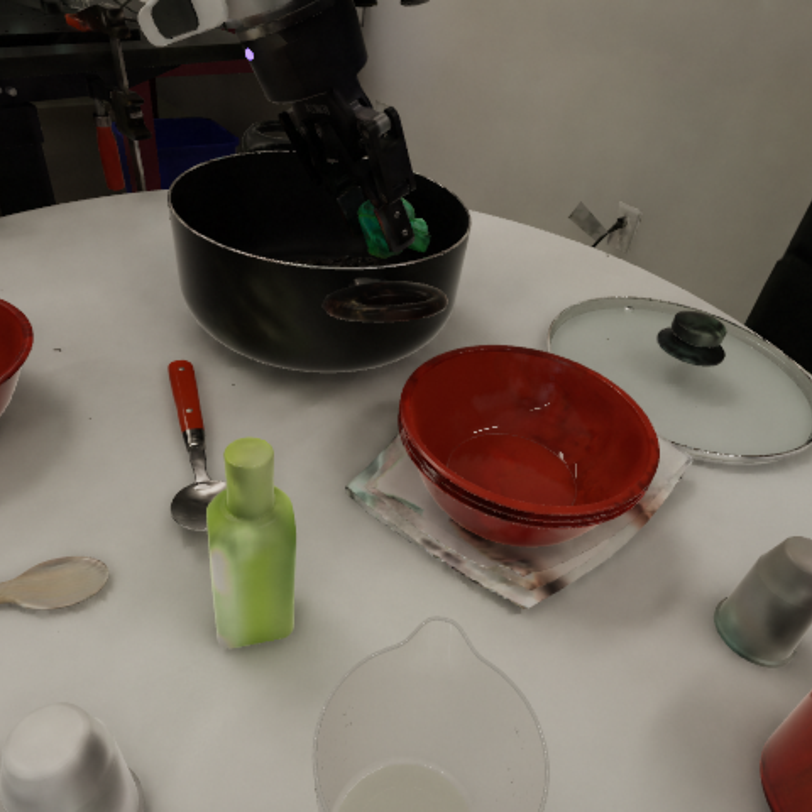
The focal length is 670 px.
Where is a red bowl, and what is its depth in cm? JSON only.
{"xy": [559, 444], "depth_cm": 47.4}
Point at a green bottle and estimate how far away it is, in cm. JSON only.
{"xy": [257, 581], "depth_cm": 31.3}
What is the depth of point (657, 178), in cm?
154.6
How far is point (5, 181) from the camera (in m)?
0.762
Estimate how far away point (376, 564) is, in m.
0.396
